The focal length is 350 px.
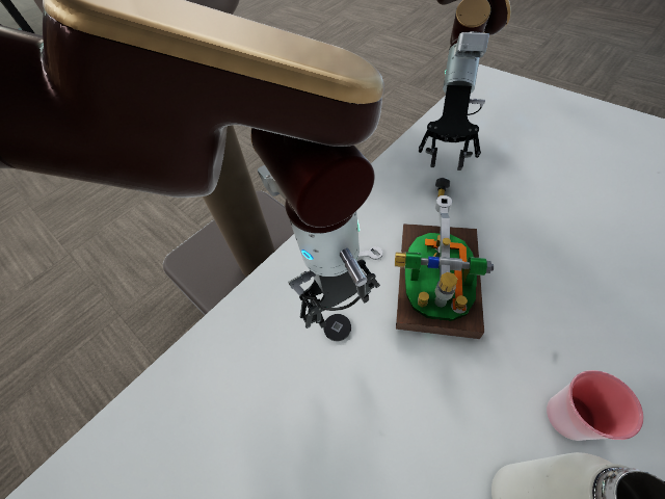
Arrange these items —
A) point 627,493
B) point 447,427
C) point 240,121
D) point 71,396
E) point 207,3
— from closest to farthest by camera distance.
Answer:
point 240,121, point 627,493, point 447,427, point 207,3, point 71,396

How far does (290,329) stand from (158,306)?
44.55 inches

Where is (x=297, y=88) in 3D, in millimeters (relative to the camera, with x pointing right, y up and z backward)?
(-17, 79, -172)

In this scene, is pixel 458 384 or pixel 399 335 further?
pixel 399 335

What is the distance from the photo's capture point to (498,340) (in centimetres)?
49.5

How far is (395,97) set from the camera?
6.896 ft

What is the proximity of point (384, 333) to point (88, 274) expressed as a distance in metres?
1.583

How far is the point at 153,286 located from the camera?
4.949ft

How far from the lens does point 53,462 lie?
46.4cm

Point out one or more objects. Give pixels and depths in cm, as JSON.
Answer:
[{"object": "lever", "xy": [446, 259], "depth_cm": 48.4}, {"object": "pink drinking cup", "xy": [610, 416], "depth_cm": 39.7}]

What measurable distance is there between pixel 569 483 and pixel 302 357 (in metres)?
0.334

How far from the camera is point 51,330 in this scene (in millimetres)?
1437

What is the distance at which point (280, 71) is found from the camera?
0.168 m

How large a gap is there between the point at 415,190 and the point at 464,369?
0.336m

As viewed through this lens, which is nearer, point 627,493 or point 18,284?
point 627,493

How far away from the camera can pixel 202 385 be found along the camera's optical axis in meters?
0.501

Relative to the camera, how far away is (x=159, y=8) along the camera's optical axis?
0.168 meters

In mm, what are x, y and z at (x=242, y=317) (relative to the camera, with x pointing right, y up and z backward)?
(-142, -108, -555)
